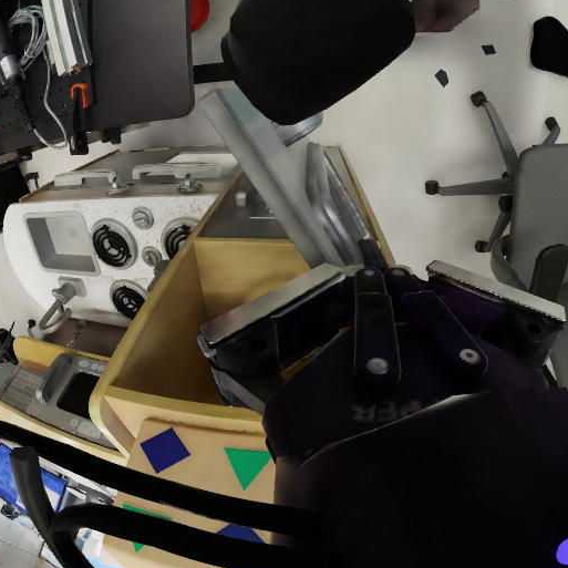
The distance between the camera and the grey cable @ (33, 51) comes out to 0.264 m.
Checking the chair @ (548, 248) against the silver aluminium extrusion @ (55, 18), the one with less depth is the silver aluminium extrusion.
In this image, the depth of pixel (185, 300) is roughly 0.405 m.
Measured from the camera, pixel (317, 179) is 0.185 m away.
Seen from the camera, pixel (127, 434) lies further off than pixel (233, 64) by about 0.222 m.
